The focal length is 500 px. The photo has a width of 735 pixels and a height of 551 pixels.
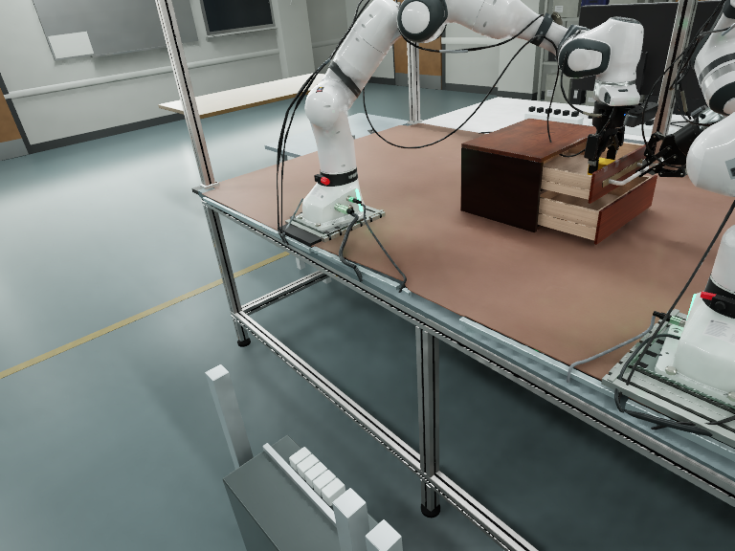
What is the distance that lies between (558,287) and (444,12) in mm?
705

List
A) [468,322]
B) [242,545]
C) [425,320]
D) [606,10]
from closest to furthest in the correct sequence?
[468,322] → [425,320] → [242,545] → [606,10]

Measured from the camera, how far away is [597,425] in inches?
34.17

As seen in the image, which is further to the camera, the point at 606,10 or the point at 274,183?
the point at 606,10

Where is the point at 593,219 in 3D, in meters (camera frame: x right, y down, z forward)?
(0.564, -0.139, 1.247)

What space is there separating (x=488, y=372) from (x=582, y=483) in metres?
0.561

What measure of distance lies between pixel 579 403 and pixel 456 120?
198.9cm

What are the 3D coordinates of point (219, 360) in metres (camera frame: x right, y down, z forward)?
(-0.660, 0.378, 2.233)

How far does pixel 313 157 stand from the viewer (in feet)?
7.184

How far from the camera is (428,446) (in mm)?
1343

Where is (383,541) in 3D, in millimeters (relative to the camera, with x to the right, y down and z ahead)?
(23, 394, 741)

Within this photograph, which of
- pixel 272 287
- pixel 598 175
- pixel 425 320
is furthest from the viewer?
pixel 272 287

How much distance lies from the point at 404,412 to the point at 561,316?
97.1 cm

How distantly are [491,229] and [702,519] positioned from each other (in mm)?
1018

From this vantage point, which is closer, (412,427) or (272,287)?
(412,427)

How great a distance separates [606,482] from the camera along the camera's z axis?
154.5 centimetres

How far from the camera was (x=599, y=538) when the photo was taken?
4.584 ft

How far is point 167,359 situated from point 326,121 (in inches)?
57.69

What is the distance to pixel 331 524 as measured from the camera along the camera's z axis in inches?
39.79

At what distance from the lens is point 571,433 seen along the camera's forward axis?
1.718 m

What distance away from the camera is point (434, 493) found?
4.790 feet

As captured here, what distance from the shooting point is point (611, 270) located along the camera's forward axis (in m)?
1.176
